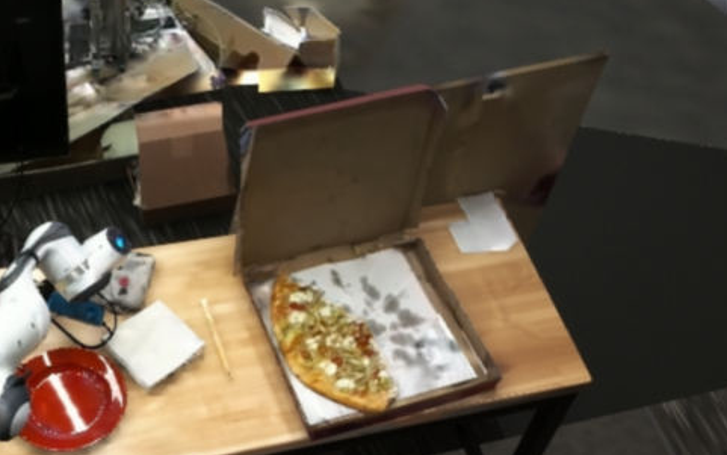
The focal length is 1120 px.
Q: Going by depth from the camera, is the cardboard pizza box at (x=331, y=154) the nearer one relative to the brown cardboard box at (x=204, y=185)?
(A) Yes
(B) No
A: (A) Yes
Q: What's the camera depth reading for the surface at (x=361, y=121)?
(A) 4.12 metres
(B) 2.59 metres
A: (B) 2.59 metres
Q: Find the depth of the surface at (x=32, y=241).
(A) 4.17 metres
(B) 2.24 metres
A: (B) 2.24 metres
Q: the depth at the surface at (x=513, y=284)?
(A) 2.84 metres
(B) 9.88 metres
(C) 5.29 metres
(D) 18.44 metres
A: (A) 2.84 metres
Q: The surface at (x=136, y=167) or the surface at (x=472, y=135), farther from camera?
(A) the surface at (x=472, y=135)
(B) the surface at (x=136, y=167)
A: (B) the surface at (x=136, y=167)
